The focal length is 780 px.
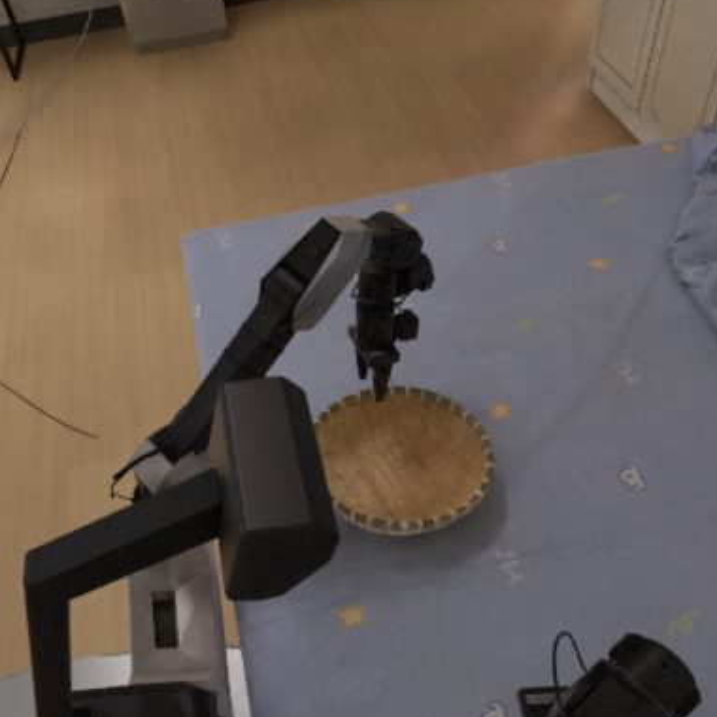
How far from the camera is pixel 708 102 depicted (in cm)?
233.2

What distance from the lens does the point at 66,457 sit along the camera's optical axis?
1892 mm

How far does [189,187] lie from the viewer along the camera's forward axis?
108.88 inches

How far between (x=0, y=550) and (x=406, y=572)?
1076 mm

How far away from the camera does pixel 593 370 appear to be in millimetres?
1390

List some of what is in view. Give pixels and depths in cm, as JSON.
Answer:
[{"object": "woven basket", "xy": [404, 502], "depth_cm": 120.0}]

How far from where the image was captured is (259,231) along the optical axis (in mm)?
1738

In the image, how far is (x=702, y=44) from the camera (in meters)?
2.32

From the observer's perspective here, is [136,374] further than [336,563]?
Yes

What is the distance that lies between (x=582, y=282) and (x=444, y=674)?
851 millimetres

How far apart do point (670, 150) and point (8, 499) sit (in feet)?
5.72

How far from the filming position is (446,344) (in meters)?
1.46

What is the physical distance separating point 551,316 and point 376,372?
1.532 ft

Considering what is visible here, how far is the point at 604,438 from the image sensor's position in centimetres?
128.0

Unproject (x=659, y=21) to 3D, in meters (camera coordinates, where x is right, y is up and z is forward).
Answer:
(0.886, 0.988, 2.510)

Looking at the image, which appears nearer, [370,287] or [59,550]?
[59,550]

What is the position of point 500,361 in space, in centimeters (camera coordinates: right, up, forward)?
(25.1, -1.0, 141.7)
